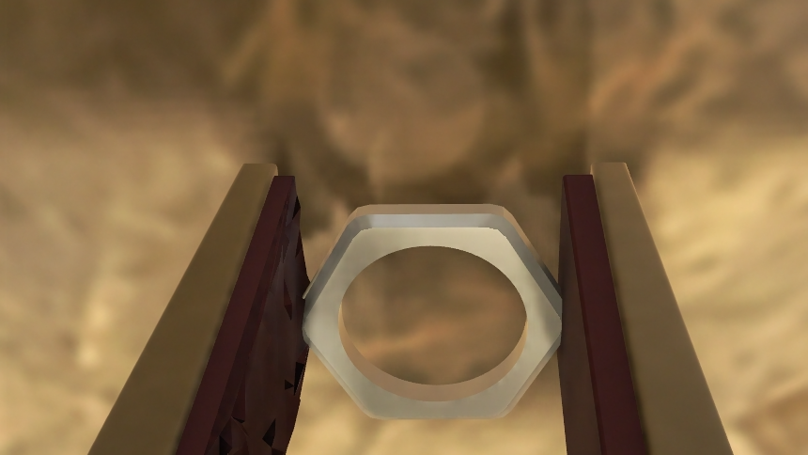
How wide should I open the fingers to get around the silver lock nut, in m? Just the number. 0.026
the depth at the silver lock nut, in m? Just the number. 0.108
